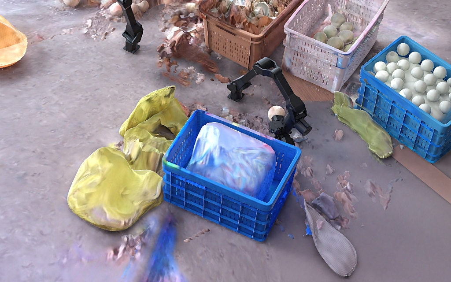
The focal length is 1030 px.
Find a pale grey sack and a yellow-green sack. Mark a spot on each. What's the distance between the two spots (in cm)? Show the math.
Pale grey sack: pixel (345, 250), depth ≈ 444.2 cm
Yellow-green sack: pixel (377, 133), depth ≈ 487.3 cm
Difference across the image ≈ 54.9 cm
Depth difference = 487.3 - 444.2 = 43.1 cm
Distance = √(difference across the image² + depth difference²) = √(54.9² + 43.1²) = 69.8 cm
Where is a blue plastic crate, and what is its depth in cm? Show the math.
Position in the image: (202, 183)
Edge pixels: (169, 147), (286, 198)
Size in pixels = √((286 - 169)² + (198 - 147)²) = 128 px
Real size ≈ 57.1 cm
Depth = focal length × real size / size in pixels = 1030 × 57.1 / 128 = 459.5 cm
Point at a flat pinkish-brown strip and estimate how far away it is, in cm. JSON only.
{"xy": [440, 179], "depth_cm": 479.2}
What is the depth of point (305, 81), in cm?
516.4
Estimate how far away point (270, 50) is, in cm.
522.7
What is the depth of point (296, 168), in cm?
477.8
